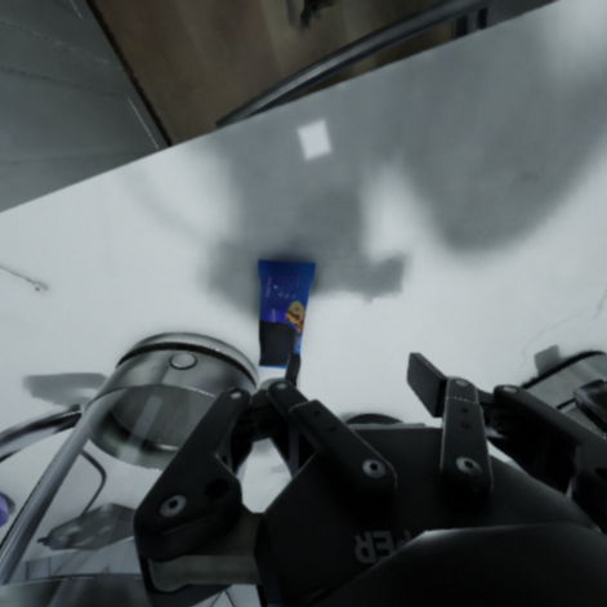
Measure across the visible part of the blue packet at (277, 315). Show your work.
Physical size ≈ 4.5 cm
Opposite edges: (259, 315), (305, 317)
Size in the image = √((305 − 259)² + (317 − 315)²) = 46 px
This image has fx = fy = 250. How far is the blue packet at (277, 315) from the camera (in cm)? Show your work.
Depth = focal length × physical size ÷ size in the image = 250 × 4.5 ÷ 46 = 24.5 cm
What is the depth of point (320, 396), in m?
0.338
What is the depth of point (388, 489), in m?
0.061
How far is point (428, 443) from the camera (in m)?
0.083
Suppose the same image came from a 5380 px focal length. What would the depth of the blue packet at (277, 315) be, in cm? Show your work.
Depth = focal length × physical size ÷ size in the image = 5380 × 4.5 ÷ 46 = 526.3 cm
